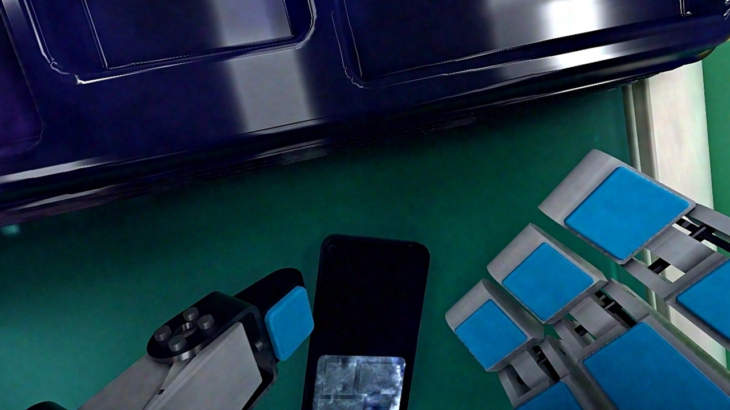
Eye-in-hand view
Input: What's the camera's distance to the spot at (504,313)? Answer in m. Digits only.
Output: 0.110
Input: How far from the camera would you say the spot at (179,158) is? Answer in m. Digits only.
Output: 0.082
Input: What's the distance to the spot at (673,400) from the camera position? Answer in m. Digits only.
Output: 0.069
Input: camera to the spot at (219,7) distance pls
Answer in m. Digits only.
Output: 0.089
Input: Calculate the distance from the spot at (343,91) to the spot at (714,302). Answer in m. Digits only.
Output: 0.111
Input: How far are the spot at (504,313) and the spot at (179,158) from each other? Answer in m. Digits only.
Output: 0.126
